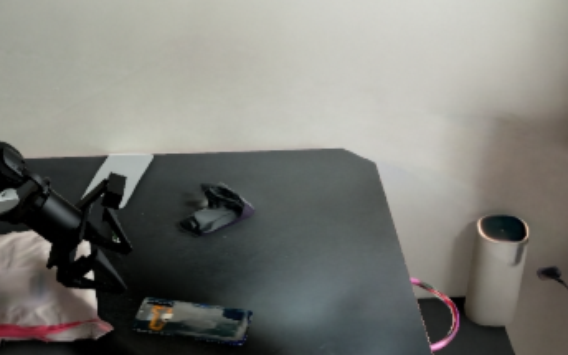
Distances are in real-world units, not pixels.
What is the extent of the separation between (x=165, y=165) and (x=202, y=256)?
10.06 inches

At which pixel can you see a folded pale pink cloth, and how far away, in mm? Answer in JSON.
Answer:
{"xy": [28, 314], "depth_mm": 1550}

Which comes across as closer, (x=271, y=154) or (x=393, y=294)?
(x=393, y=294)

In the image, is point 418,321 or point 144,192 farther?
point 144,192

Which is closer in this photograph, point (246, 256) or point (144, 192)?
point (246, 256)

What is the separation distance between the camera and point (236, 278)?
5.360 ft

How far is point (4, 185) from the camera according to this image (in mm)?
1403

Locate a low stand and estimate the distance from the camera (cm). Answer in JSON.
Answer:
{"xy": [476, 354], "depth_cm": 200.9}

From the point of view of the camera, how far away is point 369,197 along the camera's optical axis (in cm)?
181.2

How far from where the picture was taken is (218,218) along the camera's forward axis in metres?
1.736

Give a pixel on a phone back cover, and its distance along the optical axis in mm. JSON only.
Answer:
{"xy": [213, 316], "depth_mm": 1560}

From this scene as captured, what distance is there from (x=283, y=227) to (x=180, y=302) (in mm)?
236

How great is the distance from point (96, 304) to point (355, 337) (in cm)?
36.3

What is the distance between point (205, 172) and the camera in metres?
1.863

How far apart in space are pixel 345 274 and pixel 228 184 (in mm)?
293

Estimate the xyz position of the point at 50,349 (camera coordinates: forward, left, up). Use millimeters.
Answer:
(1500, 311, -229)

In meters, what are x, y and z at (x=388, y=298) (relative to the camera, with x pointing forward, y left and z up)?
(1.603, -0.149, -0.171)

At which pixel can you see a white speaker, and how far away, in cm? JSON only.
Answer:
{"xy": [501, 286], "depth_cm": 202.2}

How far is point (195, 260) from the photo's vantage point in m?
1.668

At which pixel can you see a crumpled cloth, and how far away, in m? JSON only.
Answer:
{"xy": [228, 212], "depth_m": 1.756}

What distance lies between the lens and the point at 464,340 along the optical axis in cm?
203.8

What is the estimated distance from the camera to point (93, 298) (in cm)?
158.1
